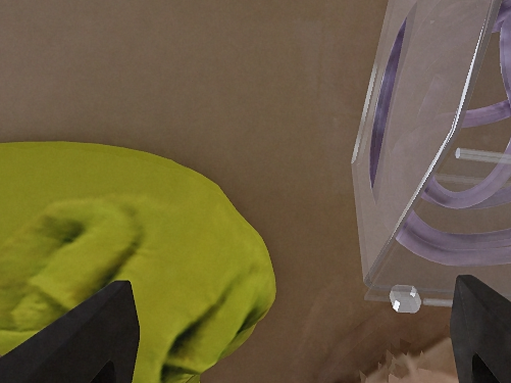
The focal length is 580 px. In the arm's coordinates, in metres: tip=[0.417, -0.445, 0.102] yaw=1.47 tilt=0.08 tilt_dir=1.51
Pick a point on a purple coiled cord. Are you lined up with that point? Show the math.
Purple coiled cord: at (509, 18)
Going straight down, the gripper lands at: (270, 71)
Gap right in the image ≈ 0.075 m
Gap up in the image ≈ 0.030 m
Image right, in the arm's axes = (cos(yaw), sin(yaw)) = (cos(1.47), sin(1.47)) = (0.101, 0.995)
Image up, in the arm's axes = (-sin(yaw), cos(yaw)) = (-0.995, 0.101)
Move = gap right * image right + gap up * image up = 0.075 * (0.101, 0.995) + 0.030 * (-0.995, 0.101) = (-0.022, 0.078) m
Goal = tip + move = (0.417, -0.445) + (-0.022, 0.078) = (0.395, -0.367) m
Distance to move = sqrt((-0.022)^2 + 0.078^2) = 0.081 m
Lined up (within 0.02 m)? 0.081 >= 0.02, so no
